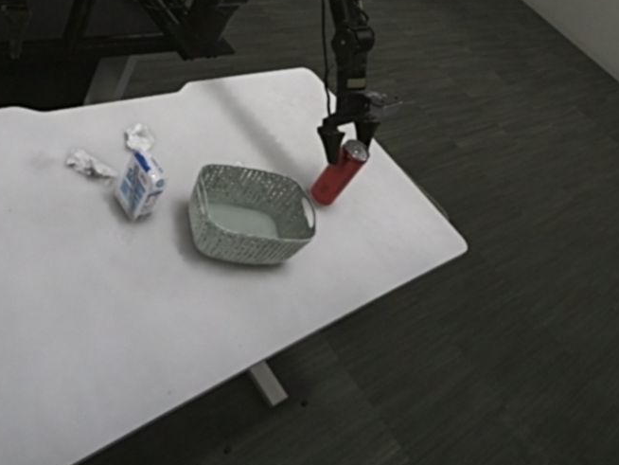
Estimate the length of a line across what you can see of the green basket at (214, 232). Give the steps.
Real size: about 17.3 cm
Edge pixels: (246, 263), (259, 169)
Apparent size = sqrt((259 - 246)^2 + (263 - 169)^2) = 95 px
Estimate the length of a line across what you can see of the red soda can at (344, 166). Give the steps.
Real size: about 15.4 cm
Edge pixels: (316, 203), (362, 143)
Apparent size = sqrt((362 - 316)^2 + (203 - 143)^2) = 76 px
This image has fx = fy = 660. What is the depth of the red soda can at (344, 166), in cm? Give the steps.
Depth = focal length * real size / apparent size = 660 * 15.4 / 76 = 133.7 cm
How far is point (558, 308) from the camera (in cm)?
268.0
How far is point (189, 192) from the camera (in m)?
1.216
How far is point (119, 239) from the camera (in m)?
1.077
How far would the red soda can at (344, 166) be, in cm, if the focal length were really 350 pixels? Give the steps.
Depth = focal length * real size / apparent size = 350 * 15.4 / 76 = 70.9 cm
